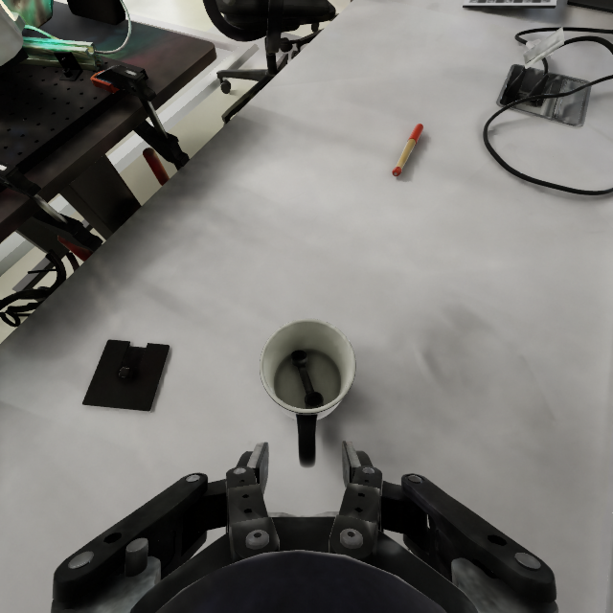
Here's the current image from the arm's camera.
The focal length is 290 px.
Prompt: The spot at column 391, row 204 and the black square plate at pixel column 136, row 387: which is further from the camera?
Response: the spot at column 391, row 204

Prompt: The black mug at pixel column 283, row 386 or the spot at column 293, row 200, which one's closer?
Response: the black mug at pixel column 283, row 386

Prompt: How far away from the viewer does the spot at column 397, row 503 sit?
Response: 12.1 centimetres

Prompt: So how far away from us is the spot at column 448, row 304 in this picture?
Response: 37.9 centimetres

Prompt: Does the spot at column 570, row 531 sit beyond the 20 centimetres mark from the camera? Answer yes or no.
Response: yes

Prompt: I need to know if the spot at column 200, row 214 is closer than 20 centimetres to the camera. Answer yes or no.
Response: no

